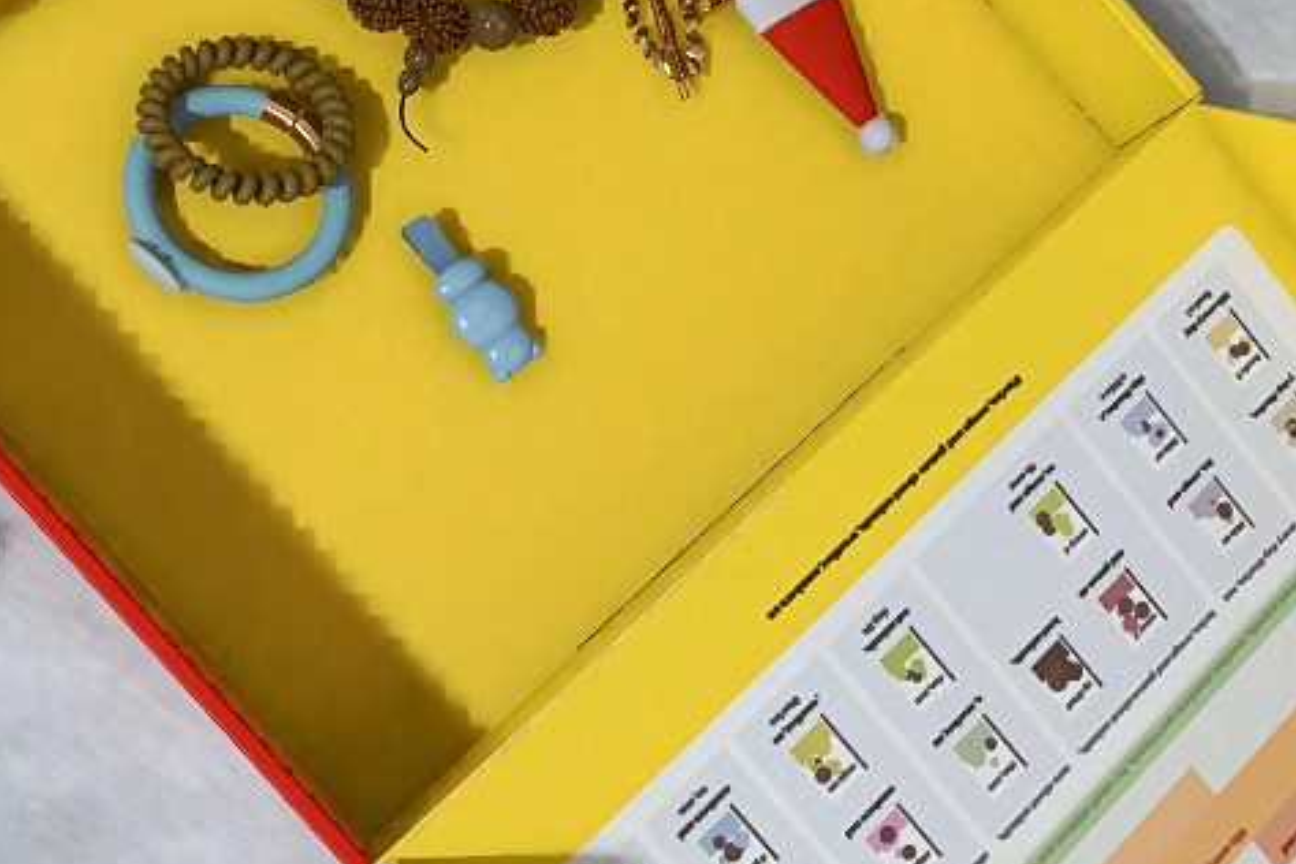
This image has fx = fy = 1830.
the blue hair clip seen at 479,302 distance from lens (mm): 547
the red santa hat hair clip seen at 818,28 observed depth (mm): 588
the brown coil hair tie width (mm): 63
